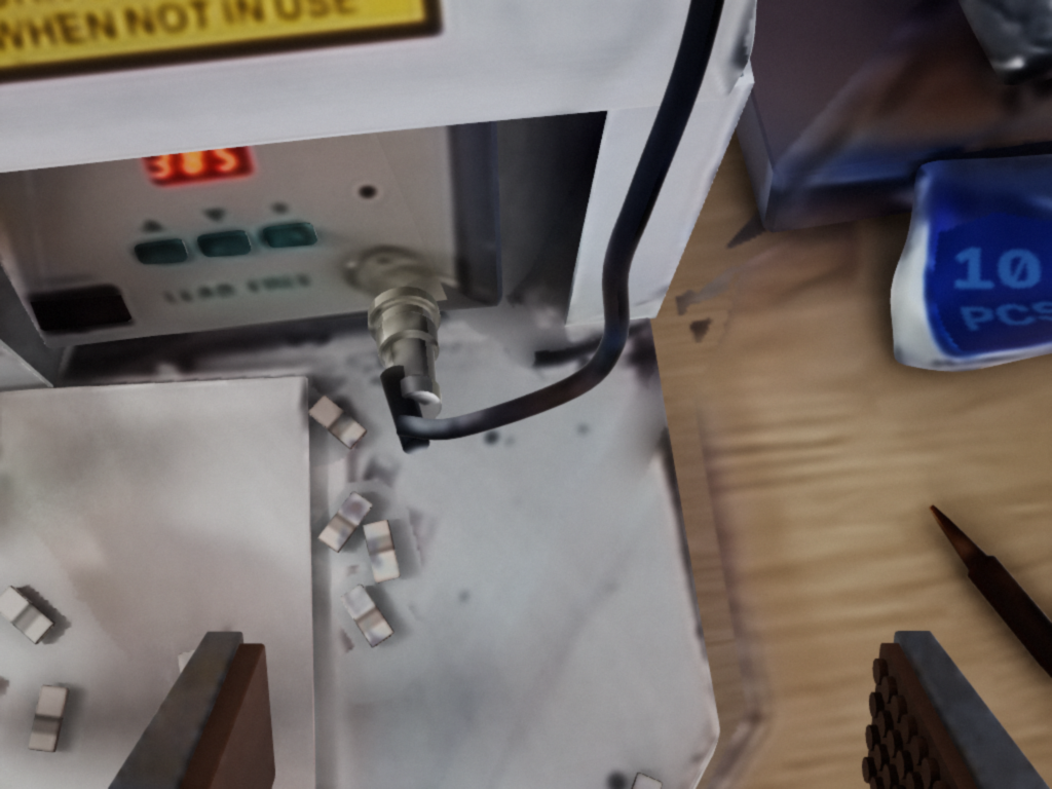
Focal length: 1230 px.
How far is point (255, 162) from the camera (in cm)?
27.2
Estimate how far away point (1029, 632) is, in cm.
32.7
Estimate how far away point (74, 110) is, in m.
0.191
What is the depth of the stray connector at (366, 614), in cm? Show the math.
True size ≈ 1.5 cm
Edge pixels: (350, 590), (383, 640)
Size in pixels = √((383 - 350)² + (640 - 590)²) = 60 px
Depth = focal length × true size / size in pixels = 1230 × 1.5 / 60 = 30.8 cm
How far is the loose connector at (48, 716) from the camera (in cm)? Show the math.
True size ≈ 1.5 cm
Edge pixels: (41, 750), (55, 686)
Size in pixels = √((55 - 41)² + (750 - 686)²) = 66 px
Depth = focal length × true size / size in pixels = 1230 × 1.5 / 66 = 28.0 cm
